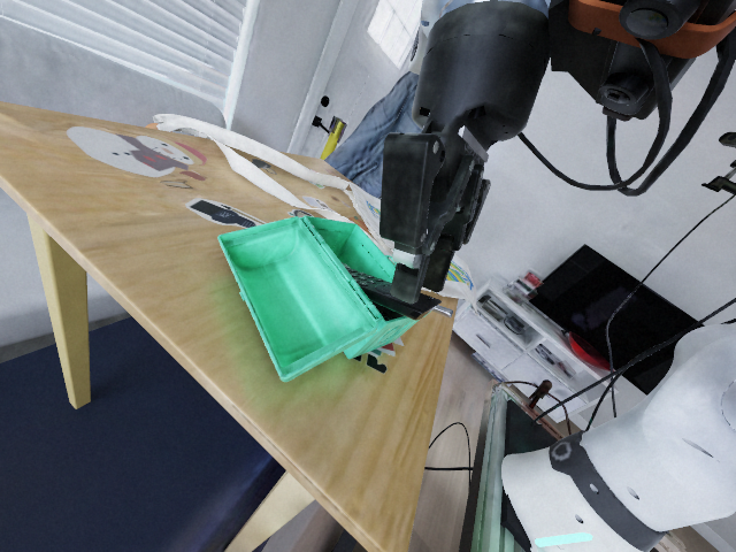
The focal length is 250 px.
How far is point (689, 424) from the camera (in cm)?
30.0
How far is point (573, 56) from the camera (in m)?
0.145
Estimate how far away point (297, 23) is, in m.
1.289
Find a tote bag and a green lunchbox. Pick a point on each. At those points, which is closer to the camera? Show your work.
Tote bag: at (237, 165), depth ~ 37.4 cm
Green lunchbox: at (301, 278), depth ~ 23.7 cm
Comparison: 23.7 < 37.4
Answer: green lunchbox
